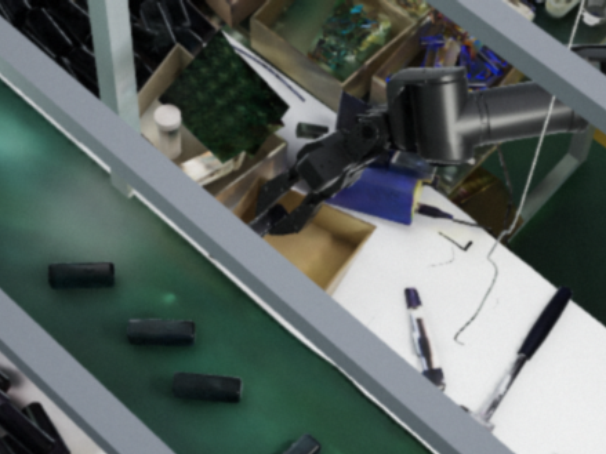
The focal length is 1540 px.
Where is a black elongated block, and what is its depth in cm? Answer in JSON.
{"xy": [100, 279], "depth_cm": 225.0}
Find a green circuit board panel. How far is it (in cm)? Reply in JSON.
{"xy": [240, 106], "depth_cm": 234.4}
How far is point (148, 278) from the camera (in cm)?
228.8
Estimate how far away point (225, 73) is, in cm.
237.2
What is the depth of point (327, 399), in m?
2.194
